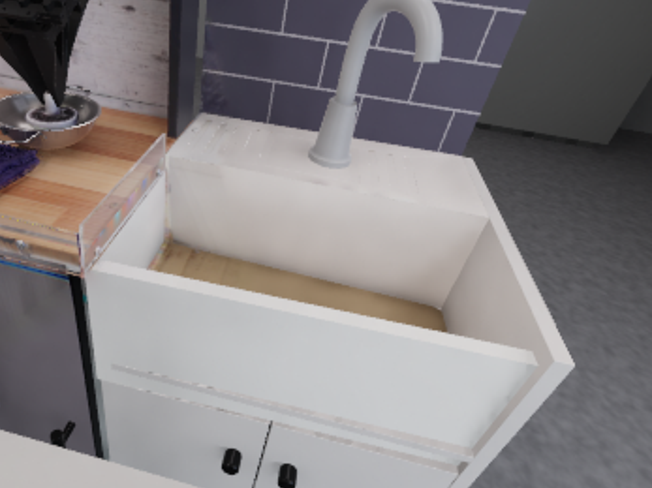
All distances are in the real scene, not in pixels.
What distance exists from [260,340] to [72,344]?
6.14 inches

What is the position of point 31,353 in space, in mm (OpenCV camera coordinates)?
(-251, 95, 338)

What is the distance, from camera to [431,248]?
1.509 feet

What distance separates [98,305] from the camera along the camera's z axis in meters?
0.302

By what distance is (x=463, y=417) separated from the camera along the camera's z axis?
352 mm

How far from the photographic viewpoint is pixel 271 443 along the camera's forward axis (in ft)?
1.253

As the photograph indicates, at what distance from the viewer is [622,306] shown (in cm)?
136.9

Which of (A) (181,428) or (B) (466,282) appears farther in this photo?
(B) (466,282)

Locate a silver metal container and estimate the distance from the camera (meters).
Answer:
(89, 107), 0.401 meters

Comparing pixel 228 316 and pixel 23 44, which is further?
pixel 23 44

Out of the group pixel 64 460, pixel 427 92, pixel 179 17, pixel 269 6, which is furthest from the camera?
pixel 427 92

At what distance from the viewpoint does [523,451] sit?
904mm

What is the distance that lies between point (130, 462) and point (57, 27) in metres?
0.408

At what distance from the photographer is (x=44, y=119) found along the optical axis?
363 mm

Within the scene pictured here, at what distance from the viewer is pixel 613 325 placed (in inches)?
50.77

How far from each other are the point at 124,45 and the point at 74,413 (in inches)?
14.65

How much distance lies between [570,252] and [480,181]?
1192 mm

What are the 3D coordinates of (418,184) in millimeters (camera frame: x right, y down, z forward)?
(82, -57, 465)
